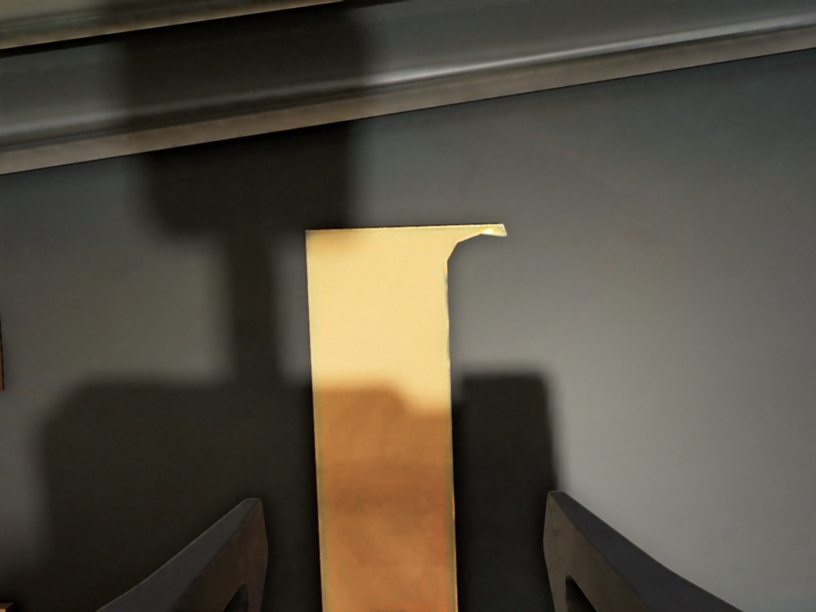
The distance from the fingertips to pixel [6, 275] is 4 inches.
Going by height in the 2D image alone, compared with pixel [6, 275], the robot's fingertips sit lower.
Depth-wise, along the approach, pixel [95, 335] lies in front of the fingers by 1 inch.
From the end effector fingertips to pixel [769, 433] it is 3 inches.
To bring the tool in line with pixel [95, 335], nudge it left.
